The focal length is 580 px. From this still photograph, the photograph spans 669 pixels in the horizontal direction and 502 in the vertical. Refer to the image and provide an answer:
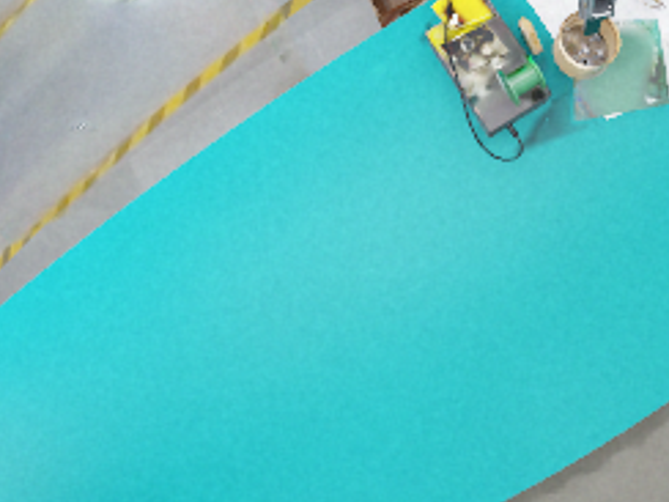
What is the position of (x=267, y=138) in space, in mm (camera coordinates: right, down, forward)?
(-104, -169, 878)

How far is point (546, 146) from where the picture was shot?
2.553ft

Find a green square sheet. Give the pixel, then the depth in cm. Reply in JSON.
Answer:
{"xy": [623, 83], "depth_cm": 74.0}

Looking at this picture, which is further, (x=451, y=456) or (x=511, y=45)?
(x=451, y=456)

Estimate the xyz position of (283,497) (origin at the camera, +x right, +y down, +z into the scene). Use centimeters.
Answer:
(-9.5, 40.8, 91.3)

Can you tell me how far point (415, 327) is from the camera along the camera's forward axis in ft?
2.760

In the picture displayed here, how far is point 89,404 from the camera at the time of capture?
99.4 cm

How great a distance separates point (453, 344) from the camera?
0.829 metres

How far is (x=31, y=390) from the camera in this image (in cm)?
103.0

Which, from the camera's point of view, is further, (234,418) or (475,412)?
(234,418)

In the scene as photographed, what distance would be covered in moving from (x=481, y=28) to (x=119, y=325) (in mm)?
750

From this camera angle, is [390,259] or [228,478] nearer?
[390,259]

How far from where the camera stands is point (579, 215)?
2.538 feet

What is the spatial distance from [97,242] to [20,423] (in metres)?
0.438

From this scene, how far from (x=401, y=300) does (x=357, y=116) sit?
0.906ft

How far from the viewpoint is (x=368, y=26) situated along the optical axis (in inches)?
62.96

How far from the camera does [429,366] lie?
2.756 ft

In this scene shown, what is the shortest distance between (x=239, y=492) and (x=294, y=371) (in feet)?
0.818

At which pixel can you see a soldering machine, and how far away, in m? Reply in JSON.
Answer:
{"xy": [472, 20], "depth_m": 0.719}
